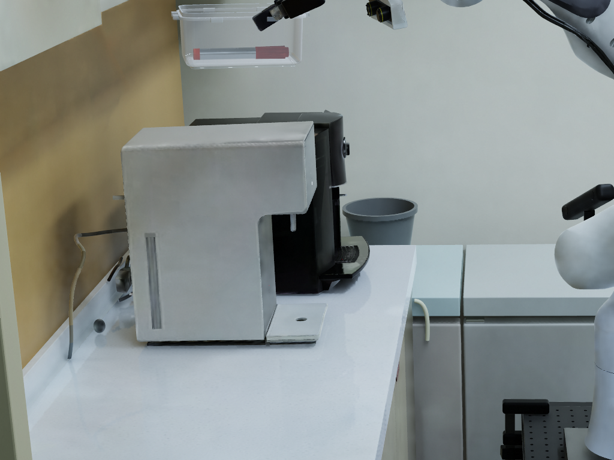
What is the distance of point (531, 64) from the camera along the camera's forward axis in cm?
344.7

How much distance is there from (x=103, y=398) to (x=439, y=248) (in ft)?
4.685

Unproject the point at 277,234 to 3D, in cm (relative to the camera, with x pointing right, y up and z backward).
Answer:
(-5.9, -0.9, -279.7)

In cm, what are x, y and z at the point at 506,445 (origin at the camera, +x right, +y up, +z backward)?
(36.3, -39.3, -251.0)

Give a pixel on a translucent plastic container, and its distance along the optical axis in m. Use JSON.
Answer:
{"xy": [231, 26], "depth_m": 1.913}

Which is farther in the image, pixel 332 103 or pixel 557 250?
pixel 332 103

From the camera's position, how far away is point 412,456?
3.146 meters

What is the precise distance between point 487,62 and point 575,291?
2.146ft

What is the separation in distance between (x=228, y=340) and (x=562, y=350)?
96.1 cm

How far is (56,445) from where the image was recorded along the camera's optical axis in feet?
7.084

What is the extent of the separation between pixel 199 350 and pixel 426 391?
0.867 meters

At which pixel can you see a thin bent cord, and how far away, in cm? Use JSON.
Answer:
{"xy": [82, 262], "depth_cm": 248.3}

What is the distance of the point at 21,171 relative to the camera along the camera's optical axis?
236.5 centimetres

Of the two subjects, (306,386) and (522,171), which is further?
(522,171)

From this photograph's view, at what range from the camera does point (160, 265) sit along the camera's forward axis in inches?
99.07

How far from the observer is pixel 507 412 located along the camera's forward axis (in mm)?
2491

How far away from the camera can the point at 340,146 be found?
9.352 ft

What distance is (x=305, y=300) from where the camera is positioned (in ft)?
9.171
